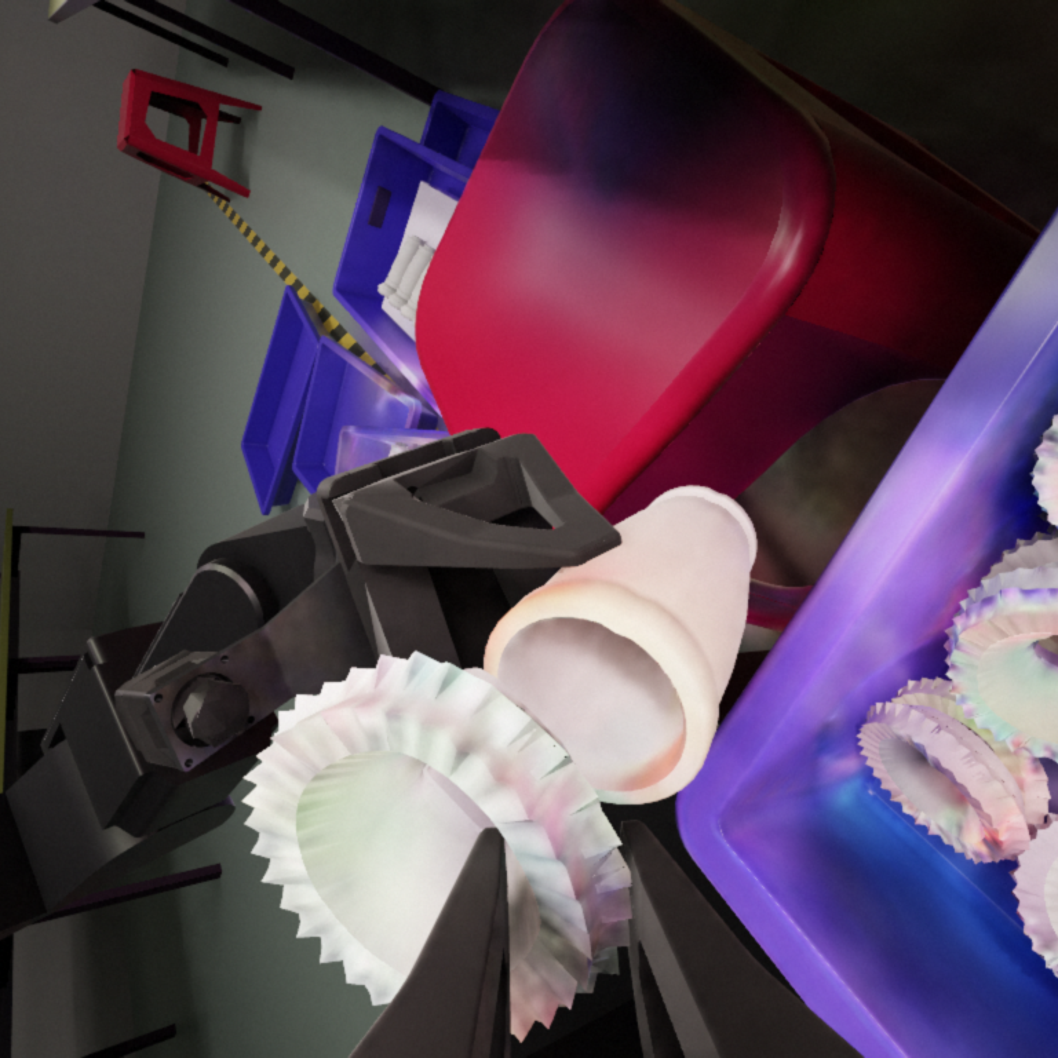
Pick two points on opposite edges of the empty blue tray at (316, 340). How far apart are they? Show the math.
Actual size ≈ 67.5 cm
Edges: (258, 506), (305, 301)
Size in the image = √((305 - 258)² + (506 - 301)²) = 210 px
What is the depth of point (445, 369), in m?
0.594
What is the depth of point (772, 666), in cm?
26.4
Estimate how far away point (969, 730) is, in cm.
25.1
